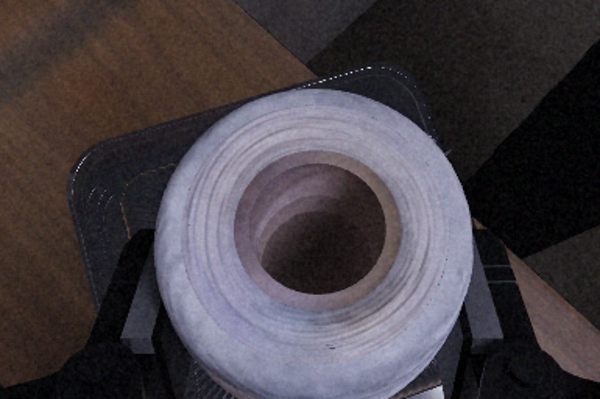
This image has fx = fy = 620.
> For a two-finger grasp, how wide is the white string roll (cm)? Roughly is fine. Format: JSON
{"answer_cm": 5}
